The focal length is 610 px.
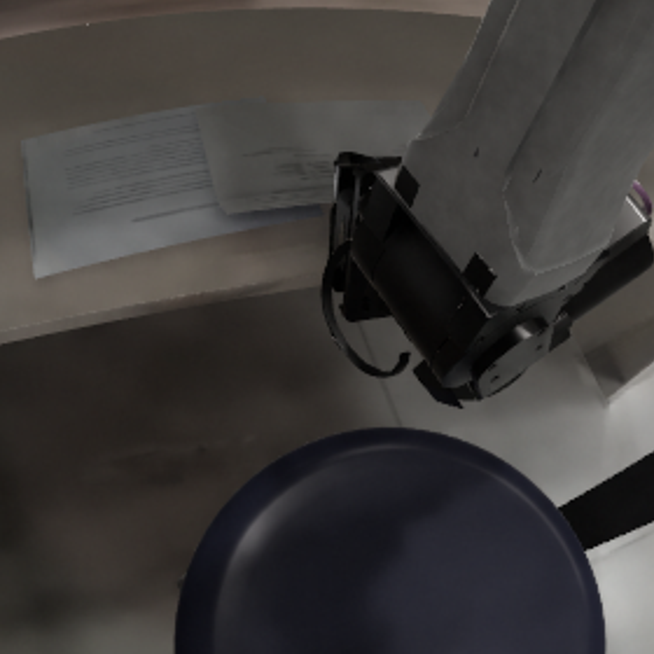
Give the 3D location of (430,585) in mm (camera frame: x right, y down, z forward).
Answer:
(70, 172, 378)

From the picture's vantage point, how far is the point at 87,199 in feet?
1.366

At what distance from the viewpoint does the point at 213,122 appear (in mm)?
478

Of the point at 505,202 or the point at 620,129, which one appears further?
the point at 505,202

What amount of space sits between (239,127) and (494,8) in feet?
1.208

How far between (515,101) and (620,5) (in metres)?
0.040

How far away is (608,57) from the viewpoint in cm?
11.6

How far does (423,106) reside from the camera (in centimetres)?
54.4

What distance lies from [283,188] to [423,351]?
0.264 meters

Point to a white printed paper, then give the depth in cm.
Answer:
[124,181], 43.1 cm

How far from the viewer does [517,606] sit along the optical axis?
14.80 inches

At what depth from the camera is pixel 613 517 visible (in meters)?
0.513

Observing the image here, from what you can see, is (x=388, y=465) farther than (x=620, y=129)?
Yes

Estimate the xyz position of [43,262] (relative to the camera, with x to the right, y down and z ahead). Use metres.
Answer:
(-0.192, -0.047, 0.382)

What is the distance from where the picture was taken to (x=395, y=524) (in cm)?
39.5

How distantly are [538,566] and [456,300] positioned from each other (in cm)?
28.1

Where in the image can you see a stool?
(449, 636)

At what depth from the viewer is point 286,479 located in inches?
15.57

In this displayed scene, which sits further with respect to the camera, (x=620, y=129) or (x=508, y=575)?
(x=508, y=575)
